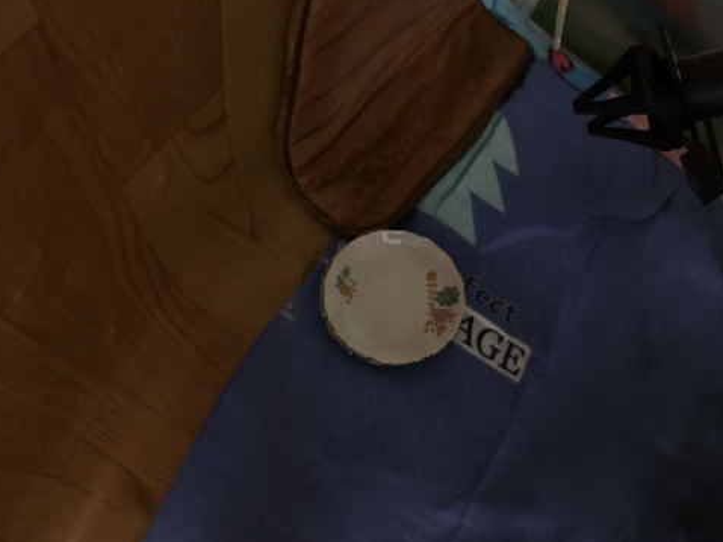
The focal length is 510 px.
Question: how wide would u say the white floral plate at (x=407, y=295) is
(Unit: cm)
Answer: around 11.3 centimetres

